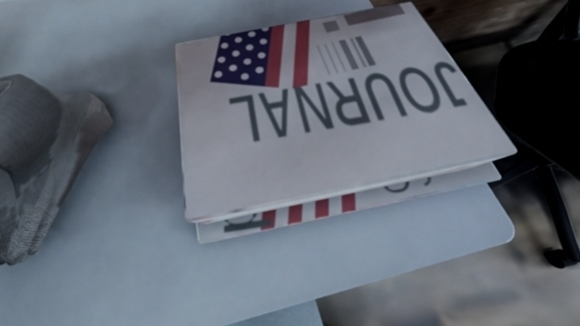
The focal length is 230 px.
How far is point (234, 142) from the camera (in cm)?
12.8
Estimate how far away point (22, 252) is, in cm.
14.9
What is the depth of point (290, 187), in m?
0.12
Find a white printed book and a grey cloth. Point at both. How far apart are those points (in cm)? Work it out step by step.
White printed book: pixel (423, 115), depth ≈ 12.8 cm
Grey cloth: pixel (2, 153), depth ≈ 14.7 cm
Difference across the image ≈ 25.4 cm
Depth difference = 14.7 − 12.8 = 1.9 cm
Total distance = √(difference across the image² + depth difference²) = √(25.4² + 1.9²) = 25.5 cm
